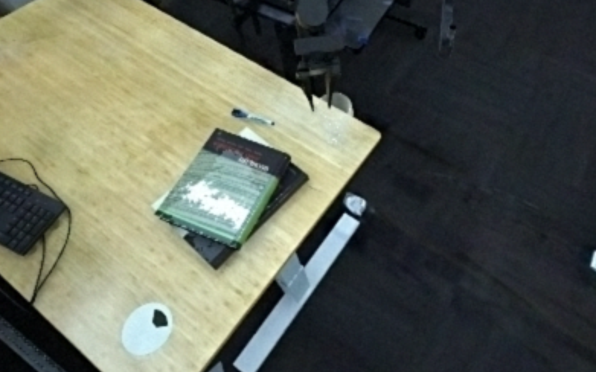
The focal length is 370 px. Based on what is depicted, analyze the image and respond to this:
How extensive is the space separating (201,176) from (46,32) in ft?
2.613

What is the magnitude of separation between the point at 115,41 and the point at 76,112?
268 mm

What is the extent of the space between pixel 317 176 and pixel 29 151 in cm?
71.6

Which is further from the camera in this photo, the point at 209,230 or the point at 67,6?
the point at 67,6

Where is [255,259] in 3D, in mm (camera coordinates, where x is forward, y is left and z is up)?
(837, 84, -155)

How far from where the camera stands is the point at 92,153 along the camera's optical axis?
3.324 feet

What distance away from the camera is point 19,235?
0.909 metres

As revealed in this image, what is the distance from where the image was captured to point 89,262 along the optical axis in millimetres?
884

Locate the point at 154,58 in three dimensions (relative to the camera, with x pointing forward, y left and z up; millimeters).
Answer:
(1147, 413, 384)

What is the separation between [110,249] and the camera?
2.925ft

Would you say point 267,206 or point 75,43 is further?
point 75,43

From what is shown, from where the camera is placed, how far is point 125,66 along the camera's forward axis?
114.3 centimetres

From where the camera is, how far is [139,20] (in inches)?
48.46

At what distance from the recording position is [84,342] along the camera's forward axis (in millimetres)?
813

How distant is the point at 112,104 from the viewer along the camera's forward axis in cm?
108.1

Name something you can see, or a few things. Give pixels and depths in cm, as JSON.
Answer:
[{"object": "clear glass", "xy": [337, 127], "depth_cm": 84.0}]

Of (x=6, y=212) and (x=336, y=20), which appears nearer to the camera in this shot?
(x=6, y=212)

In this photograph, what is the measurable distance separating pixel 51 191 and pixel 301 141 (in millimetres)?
588
